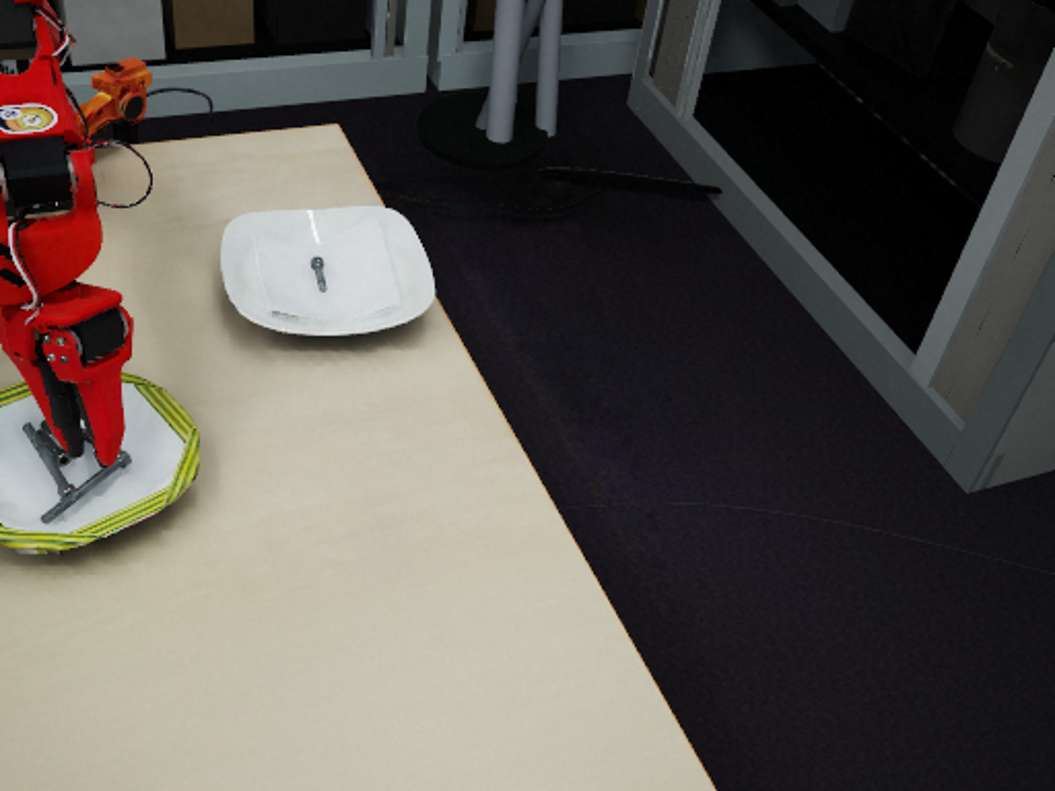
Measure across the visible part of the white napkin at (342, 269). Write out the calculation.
True size ≈ 9.6 cm
Edge pixels: (261, 282), (391, 262)
Apparent size = √((391 - 261)² + (282 - 262)²) = 132 px
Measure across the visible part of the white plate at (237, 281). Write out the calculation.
True size ≈ 14.8 cm
Edge pixels: (222, 277), (430, 266)
Apparent size = √((430 - 222)² + (277 - 266)²) = 208 px
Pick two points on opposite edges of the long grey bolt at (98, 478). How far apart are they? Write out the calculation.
True size ≈ 6.6 cm
Edge pixels: (44, 522), (129, 454)
Apparent size = √((129 - 44)² + (522 - 454)²) = 109 px
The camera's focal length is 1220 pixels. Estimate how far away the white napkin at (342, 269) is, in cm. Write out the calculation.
Depth = focal length × true size / apparent size = 1220 × 9.6 / 132 = 88.7 cm
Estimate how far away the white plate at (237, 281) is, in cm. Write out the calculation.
Depth = focal length × true size / apparent size = 1220 × 14.8 / 208 = 86.8 cm
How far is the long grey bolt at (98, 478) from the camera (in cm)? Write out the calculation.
Depth = focal length × true size / apparent size = 1220 × 6.6 / 109 = 73.9 cm
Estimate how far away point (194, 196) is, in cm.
96.6
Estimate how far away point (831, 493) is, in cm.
185.7
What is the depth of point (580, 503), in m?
1.775
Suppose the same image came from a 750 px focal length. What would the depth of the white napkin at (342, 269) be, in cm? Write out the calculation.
Depth = focal length × true size / apparent size = 750 × 9.6 / 132 = 54.5 cm
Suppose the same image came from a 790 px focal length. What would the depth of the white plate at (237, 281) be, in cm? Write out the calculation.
Depth = focal length × true size / apparent size = 790 × 14.8 / 208 = 56.2 cm
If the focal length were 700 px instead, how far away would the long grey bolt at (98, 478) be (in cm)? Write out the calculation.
Depth = focal length × true size / apparent size = 700 × 6.6 / 109 = 42.4 cm
